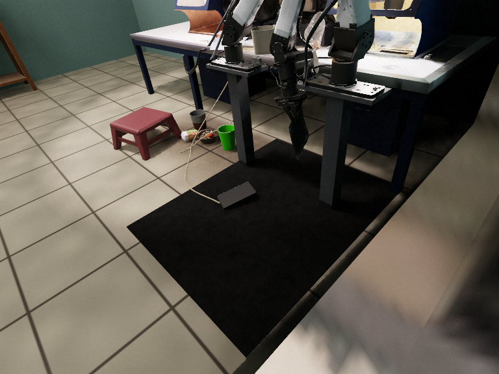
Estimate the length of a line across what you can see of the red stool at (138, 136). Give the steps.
Physical size ≈ 34.9 cm
Opposite edges: (113, 149), (174, 118)
Apparent size = √((174 - 113)² + (149 - 118)²) = 68 px
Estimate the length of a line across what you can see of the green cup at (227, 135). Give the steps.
Physical size ≈ 12.3 cm
Opposite edges: (225, 124), (230, 150)
Apparent size = √((230 - 225)² + (150 - 124)²) = 26 px
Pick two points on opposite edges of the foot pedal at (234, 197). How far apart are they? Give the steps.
Physical size ≈ 13.3 cm
Opposite edges: (221, 204), (253, 188)
Apparent size = √((253 - 221)² + (204 - 188)²) = 36 px
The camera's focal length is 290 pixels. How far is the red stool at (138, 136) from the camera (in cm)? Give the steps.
Depth = focal length × physical size / apparent size = 290 × 34.9 / 68 = 148.8 cm
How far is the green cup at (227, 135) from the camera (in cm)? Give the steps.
Depth = focal length × physical size / apparent size = 290 × 12.3 / 26 = 137.2 cm
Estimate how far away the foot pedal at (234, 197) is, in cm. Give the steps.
Depth = focal length × physical size / apparent size = 290 × 13.3 / 36 = 107.1 cm
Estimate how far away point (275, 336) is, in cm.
67.3
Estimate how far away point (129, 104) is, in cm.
197.5
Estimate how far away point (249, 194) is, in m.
1.046
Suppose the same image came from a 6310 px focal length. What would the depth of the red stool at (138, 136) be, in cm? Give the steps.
Depth = focal length × physical size / apparent size = 6310 × 34.9 / 68 = 3238.5 cm
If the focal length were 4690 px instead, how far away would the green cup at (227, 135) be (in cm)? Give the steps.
Depth = focal length × physical size / apparent size = 4690 × 12.3 / 26 = 2218.7 cm
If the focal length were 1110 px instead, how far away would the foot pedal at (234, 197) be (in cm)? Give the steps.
Depth = focal length × physical size / apparent size = 1110 × 13.3 / 36 = 410.1 cm
